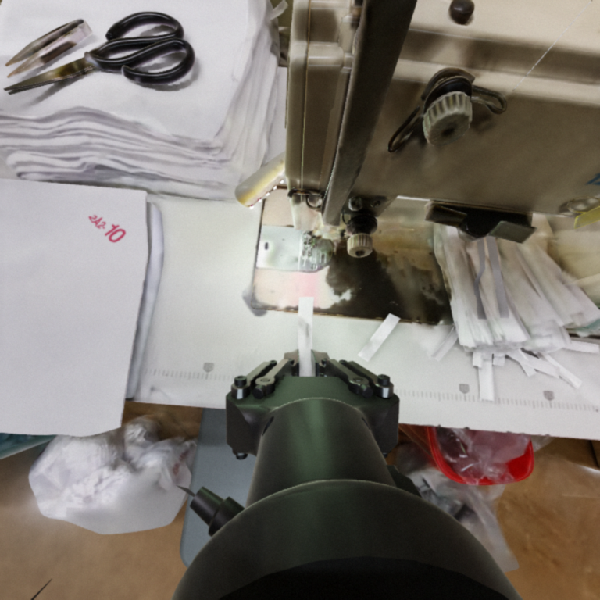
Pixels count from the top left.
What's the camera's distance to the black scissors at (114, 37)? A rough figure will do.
~26 cm
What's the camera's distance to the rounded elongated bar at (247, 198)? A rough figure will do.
~18 cm
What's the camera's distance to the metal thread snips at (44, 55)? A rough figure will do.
~26 cm
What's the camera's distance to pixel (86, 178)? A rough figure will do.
~29 cm
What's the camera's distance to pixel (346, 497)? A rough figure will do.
~4 cm
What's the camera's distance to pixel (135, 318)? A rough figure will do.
~24 cm
